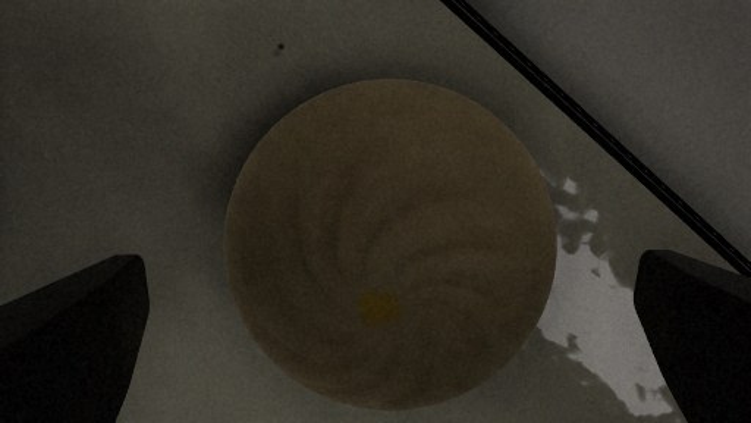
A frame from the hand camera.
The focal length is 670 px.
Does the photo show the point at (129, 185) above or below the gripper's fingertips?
above

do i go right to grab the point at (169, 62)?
no

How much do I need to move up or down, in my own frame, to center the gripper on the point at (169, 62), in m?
up: 0.030 m

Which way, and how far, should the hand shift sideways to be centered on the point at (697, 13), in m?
right: 0.068 m

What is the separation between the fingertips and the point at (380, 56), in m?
0.046 m

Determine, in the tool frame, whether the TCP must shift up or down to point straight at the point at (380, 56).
up

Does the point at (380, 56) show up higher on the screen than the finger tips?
yes

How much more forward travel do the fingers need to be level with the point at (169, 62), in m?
0.035 m

